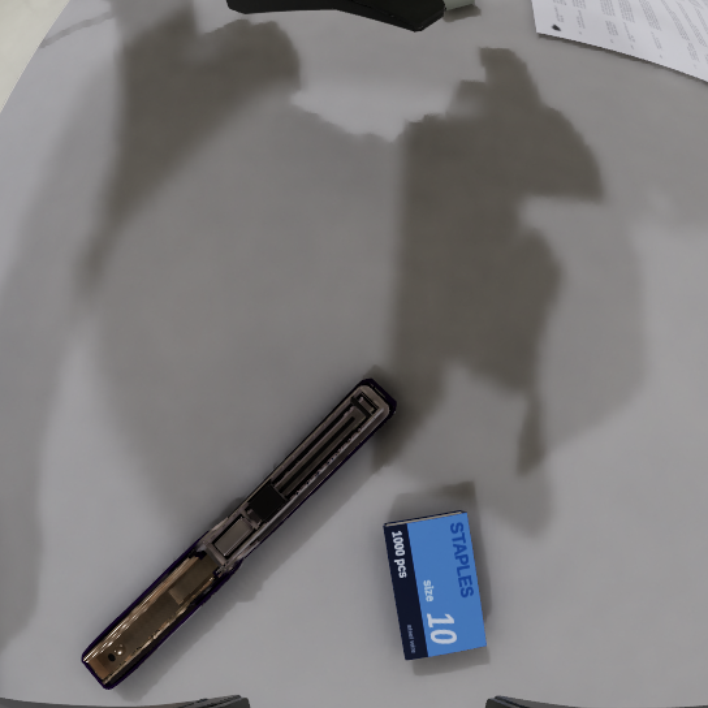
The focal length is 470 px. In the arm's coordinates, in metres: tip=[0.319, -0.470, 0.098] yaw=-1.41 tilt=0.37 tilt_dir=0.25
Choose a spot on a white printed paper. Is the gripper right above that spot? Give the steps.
White printed paper: pixel (638, 11)
Going straight down, the gripper lands at: (378, 599)
Error right in the image ≈ 0.183 m
Error up in the image ≈ 0.340 m
Image right, in the arm's axes = (cos(yaw), sin(yaw)) = (cos(-1.41), sin(-1.41)) = (0.160, -0.987)
Image up, in the arm's axes = (-sin(yaw), cos(yaw)) = (0.987, 0.160)
Move = error right * image right + error up * image up = 0.183 * (0.160, -0.987) + 0.340 * (0.987, 0.160) = (0.365, -0.126) m
New position = tip + move = (0.319, -0.470) + (0.365, -0.126) = (0.684, -0.596) m
Distance to move = sqrt(0.365^2 + (-0.126)^2) = 0.386 m
Lined up (within 0.02 m)? 0.386 >= 0.02, so no
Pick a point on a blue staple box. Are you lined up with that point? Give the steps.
Blue staple box: pixel (419, 573)
Going straight down, the gripper lands at: (378, 599)
Error right in the image ≈ 0.014 m
Error up in the image ≈ 0.013 m
Image right, in the arm's axes = (cos(yaw), sin(yaw)) = (cos(-1.41), sin(-1.41)) = (0.160, -0.987)
Image up, in the arm's axes = (-sin(yaw), cos(yaw)) = (0.987, 0.160)
Move = error right * image right + error up * image up = 0.014 * (0.160, -0.987) + 0.013 * (0.987, 0.160) = (0.015, -0.012) m
New position = tip + move = (0.319, -0.470) + (0.015, -0.012) = (0.334, -0.482) m
Distance to move = sqrt(0.015^2 + (-0.012)^2) = 0.019 m
Lined up (within 0.02 m)? 0.019 < 0.02, so yes
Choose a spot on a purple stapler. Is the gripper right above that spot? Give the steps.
Purple stapler: pixel (202, 560)
Going straight down, the gripper lands at: (378, 599)
Error right in the image ≈ -0.065 m
Error up in the image ≈ 0.013 m
Image right, in the arm's axes = (cos(yaw), sin(yaw)) = (cos(-1.41), sin(-1.41)) = (0.160, -0.987)
Image up, in the arm's axes = (-sin(yaw), cos(yaw)) = (0.987, 0.160)
Move = error right * image right + error up * image up = -0.065 * (0.160, -0.987) + 0.013 * (0.987, 0.160) = (0.002, 0.066) m
New position = tip + move = (0.319, -0.470) + (0.002, 0.066) = (0.321, -0.404) m
Distance to move = sqrt(0.002^2 + 0.066^2) = 0.066 m
Lined up (within 0.02 m)? 0.066 >= 0.02, so no
